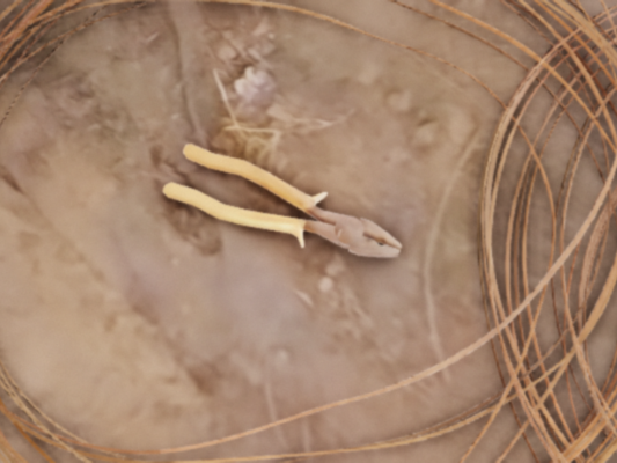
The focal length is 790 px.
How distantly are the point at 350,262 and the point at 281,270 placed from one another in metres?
0.056

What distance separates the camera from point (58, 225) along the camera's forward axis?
63.5 cm

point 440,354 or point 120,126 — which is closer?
point 440,354

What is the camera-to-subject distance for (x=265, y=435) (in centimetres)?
57.9

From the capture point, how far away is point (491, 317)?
0.615 metres

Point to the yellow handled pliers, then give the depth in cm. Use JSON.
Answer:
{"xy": [345, 226], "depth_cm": 61.9}

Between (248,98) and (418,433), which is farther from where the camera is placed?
(248,98)

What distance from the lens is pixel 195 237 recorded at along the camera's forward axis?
0.629 m

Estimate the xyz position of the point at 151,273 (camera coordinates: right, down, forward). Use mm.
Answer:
(-121, 32, 612)

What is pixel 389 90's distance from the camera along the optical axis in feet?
2.255

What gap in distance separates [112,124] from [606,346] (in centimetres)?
43.9

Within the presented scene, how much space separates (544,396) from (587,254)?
12.4 cm

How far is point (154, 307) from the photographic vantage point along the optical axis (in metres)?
0.613

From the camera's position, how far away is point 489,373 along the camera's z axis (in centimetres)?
60.1

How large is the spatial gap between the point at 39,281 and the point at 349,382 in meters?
0.252

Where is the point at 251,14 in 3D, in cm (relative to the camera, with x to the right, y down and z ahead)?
(-5.2, -19.8, 72.3)

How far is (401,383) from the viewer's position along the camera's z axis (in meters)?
0.525

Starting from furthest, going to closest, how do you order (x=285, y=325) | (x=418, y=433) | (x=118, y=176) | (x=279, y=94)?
(x=279, y=94), (x=118, y=176), (x=285, y=325), (x=418, y=433)
